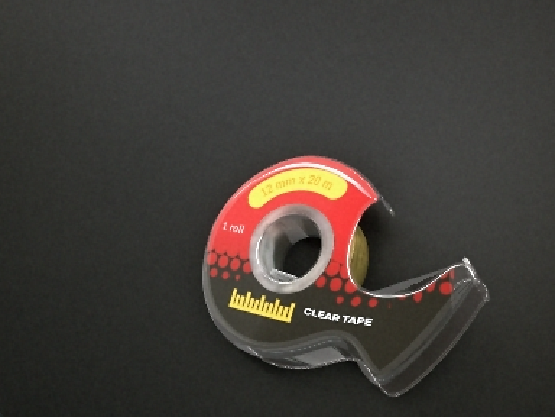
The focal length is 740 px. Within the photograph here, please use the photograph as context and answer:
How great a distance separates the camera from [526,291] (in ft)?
0.696

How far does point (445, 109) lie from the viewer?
0.244m

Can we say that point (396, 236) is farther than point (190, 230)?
No

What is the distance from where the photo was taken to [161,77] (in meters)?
0.318

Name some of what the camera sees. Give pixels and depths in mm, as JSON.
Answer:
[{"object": "clear tape dispenser", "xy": [328, 201], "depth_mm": 236}]

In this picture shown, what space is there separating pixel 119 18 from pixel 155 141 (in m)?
0.076

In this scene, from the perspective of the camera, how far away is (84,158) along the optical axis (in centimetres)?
32.6

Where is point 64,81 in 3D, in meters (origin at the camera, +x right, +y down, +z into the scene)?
(-0.102, -0.060, 0.352)

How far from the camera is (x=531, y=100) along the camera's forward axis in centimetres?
23.0

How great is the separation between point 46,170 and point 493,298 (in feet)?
0.692

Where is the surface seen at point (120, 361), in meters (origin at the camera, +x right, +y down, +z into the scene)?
(-0.059, 0.057, 0.278)

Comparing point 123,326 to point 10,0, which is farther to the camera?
point 10,0

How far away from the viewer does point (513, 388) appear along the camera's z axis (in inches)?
8.08

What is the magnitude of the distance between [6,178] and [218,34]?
0.414ft

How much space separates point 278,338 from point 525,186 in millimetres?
87

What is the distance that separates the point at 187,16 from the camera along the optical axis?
0.323 metres

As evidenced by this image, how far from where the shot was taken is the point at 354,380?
0.229 meters

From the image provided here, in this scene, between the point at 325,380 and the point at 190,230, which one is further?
the point at 190,230
